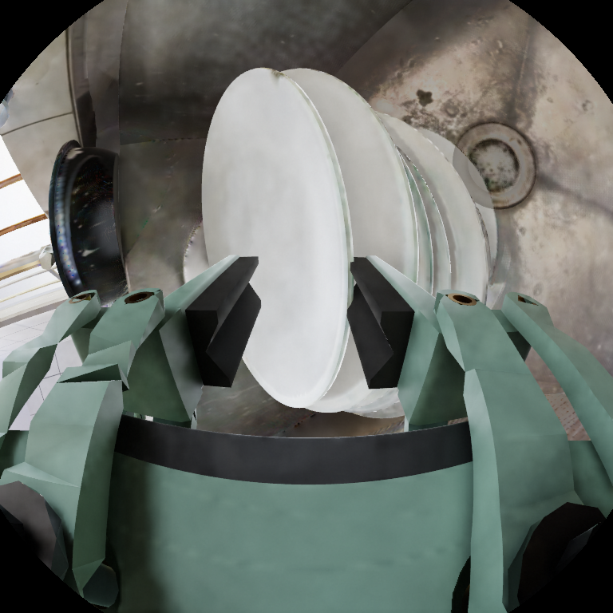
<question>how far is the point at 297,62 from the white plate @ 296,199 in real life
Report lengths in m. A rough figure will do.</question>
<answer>about 0.30 m</answer>
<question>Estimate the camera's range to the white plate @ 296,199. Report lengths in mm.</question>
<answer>about 132 mm</answer>
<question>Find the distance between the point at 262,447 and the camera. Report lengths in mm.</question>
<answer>about 21 mm</answer>
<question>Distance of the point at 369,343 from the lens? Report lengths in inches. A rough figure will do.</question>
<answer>about 3 in</answer>
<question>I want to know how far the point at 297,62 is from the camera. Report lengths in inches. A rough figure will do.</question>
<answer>about 9 in</answer>
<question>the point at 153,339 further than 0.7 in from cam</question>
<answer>yes</answer>
